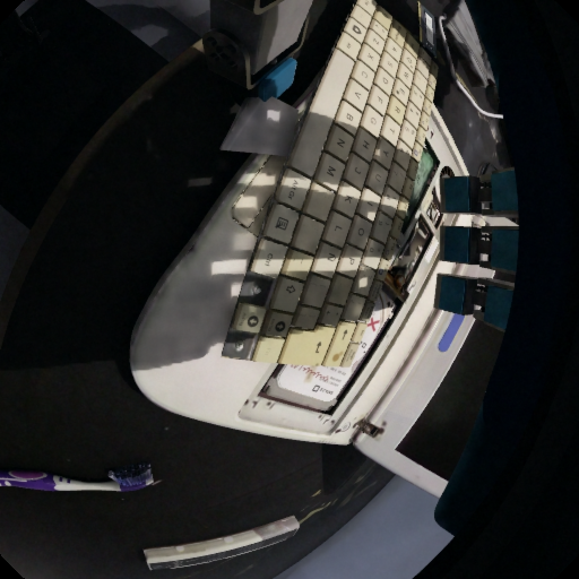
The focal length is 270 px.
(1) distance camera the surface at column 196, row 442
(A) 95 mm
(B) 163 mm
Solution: (B)
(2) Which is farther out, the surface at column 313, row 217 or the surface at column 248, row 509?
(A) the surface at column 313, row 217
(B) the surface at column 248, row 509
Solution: (B)
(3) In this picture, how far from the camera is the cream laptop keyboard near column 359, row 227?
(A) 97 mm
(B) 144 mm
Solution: (B)
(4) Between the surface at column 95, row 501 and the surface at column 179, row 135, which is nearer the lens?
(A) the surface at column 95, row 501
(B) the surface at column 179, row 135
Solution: (B)
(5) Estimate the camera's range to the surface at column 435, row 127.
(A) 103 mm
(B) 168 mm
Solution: (B)
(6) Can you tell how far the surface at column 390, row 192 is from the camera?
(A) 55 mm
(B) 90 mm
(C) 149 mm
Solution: (C)
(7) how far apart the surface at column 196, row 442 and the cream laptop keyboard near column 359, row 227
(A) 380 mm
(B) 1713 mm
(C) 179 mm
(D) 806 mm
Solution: (C)
